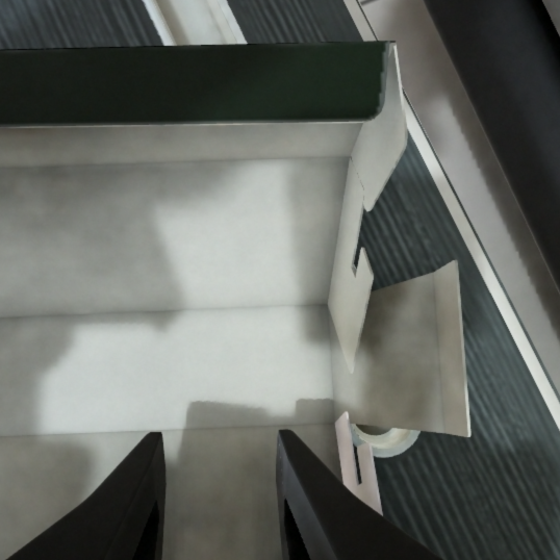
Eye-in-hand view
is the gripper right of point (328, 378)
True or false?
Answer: false
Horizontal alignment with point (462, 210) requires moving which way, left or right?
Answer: right
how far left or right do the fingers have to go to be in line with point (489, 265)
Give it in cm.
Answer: right 7 centimetres
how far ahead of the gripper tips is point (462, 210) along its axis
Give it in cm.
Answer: 6 centimetres
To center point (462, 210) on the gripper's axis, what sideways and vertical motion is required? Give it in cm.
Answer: right 7 centimetres / up 4 centimetres
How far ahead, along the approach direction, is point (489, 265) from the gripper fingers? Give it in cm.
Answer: 5 centimetres
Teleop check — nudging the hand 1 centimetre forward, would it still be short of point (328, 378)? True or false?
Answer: true
